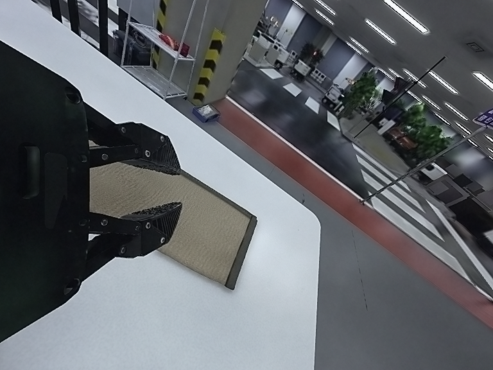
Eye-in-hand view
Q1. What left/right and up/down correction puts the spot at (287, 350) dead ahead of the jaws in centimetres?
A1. 13.4 cm right, 24.6 cm down

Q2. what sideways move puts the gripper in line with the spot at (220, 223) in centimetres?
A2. 1.4 cm right

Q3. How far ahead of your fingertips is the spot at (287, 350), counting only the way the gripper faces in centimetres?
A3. 8.4 cm

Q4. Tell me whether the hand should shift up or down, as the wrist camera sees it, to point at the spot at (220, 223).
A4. down

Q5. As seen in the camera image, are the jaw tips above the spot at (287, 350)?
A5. yes

